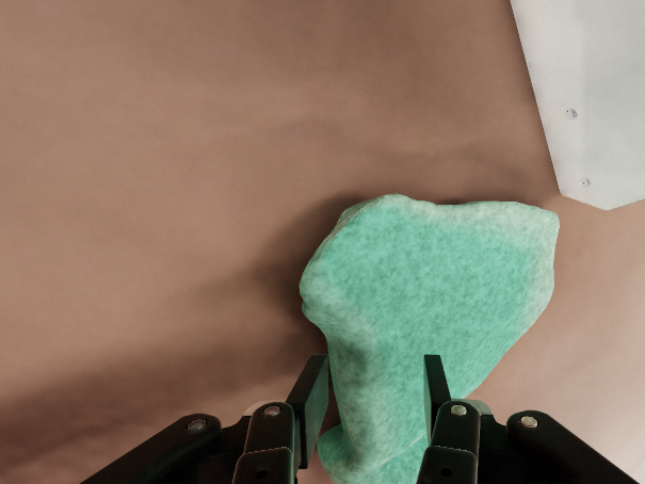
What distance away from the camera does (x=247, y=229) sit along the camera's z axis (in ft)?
0.504

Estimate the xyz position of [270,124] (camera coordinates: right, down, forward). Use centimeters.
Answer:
(-1.6, -4.1, 14.0)

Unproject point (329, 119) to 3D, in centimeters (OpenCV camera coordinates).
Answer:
(0.4, -4.6, 14.6)

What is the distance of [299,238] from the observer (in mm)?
162

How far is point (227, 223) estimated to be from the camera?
0.493 feet

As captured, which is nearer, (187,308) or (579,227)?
(187,308)

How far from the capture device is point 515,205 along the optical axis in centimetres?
17.1

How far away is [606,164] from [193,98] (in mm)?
177

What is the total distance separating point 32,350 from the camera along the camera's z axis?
147 millimetres

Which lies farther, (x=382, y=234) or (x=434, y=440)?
(x=382, y=234)

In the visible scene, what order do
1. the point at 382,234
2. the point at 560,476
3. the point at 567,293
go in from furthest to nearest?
the point at 567,293 > the point at 382,234 > the point at 560,476

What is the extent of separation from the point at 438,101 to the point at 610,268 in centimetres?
22.1

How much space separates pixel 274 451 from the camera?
3.67 inches

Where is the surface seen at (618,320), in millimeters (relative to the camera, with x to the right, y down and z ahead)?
(268, 72, 303)

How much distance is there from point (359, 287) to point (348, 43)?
0.089m

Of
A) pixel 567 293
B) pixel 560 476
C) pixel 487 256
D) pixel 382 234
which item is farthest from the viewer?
pixel 567 293

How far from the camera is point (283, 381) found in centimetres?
19.0

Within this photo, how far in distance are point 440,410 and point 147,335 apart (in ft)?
0.357

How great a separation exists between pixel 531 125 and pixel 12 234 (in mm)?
208

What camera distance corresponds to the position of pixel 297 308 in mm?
176

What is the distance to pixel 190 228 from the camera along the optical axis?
0.147 m

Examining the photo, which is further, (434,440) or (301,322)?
(301,322)

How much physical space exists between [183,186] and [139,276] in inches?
1.38
